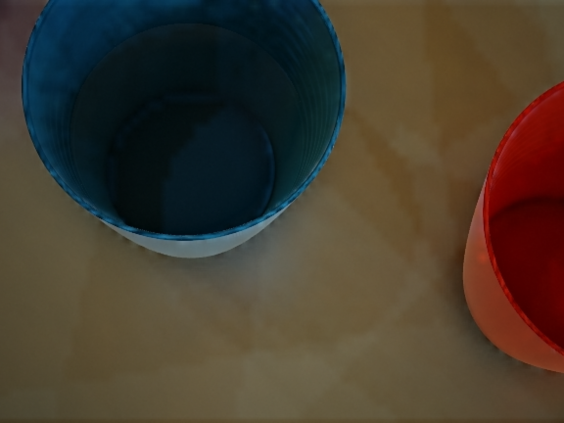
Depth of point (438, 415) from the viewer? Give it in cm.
36.8 cm
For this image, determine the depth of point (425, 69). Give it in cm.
39.1 cm
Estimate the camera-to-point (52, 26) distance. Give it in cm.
30.3 cm
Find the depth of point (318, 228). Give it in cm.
37.8 cm
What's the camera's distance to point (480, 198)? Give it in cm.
30.6 cm
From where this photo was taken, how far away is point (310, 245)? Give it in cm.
37.7 cm
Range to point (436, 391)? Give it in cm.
36.9 cm
